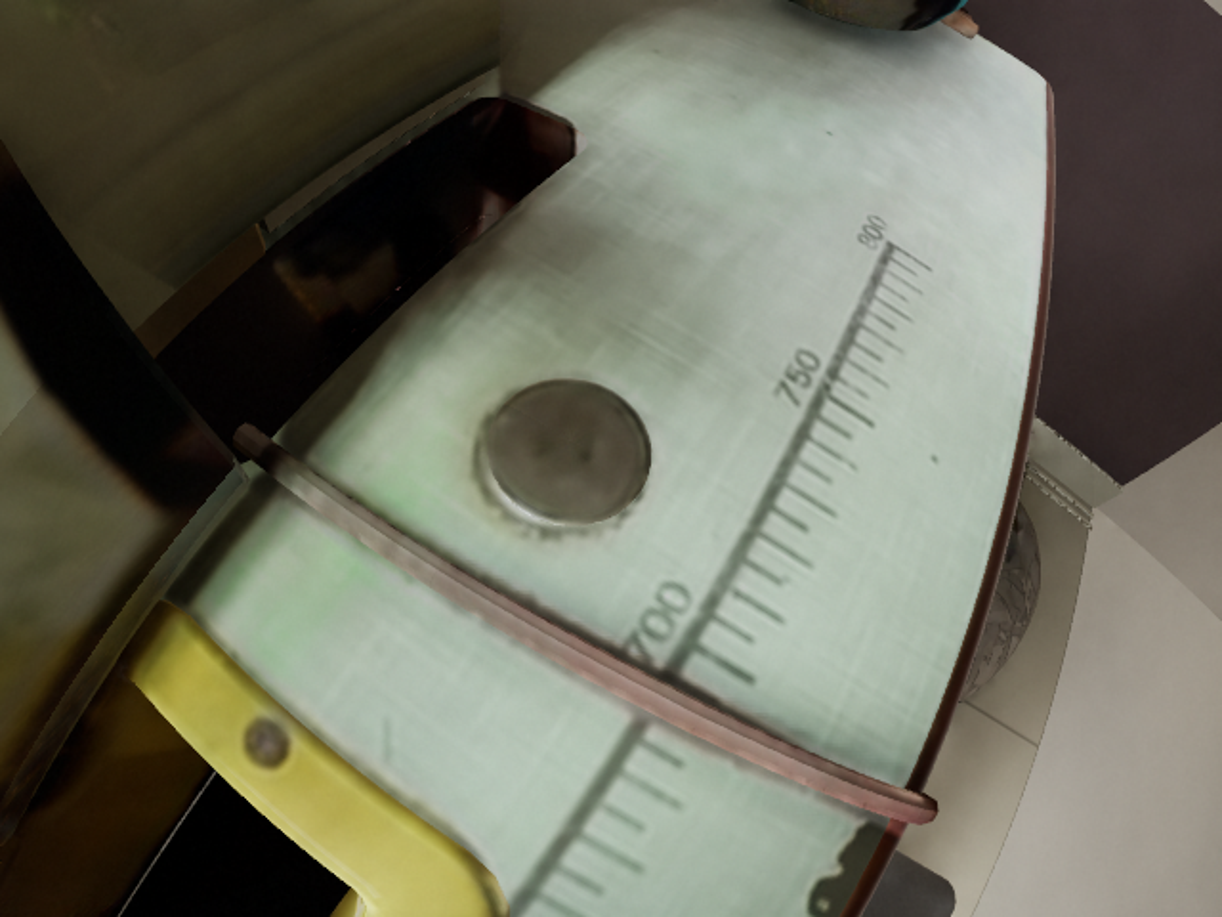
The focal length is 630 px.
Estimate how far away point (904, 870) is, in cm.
54.4
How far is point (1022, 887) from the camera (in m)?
0.693
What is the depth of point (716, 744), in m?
0.075
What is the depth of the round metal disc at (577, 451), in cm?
9.2
